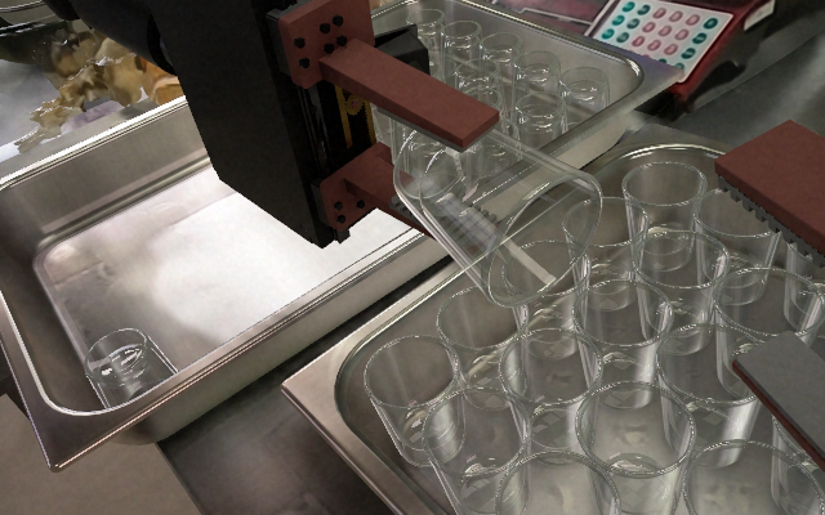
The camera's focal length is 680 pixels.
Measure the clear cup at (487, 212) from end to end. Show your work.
Actual span: about 7.3 cm
Edge pixels: (394, 167), (579, 257)
Span in pixels = sqrt((579 - 394)^2 + (257 - 167)^2) = 206 px
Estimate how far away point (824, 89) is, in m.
0.60
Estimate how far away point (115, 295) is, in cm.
54.2
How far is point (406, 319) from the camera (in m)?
0.39
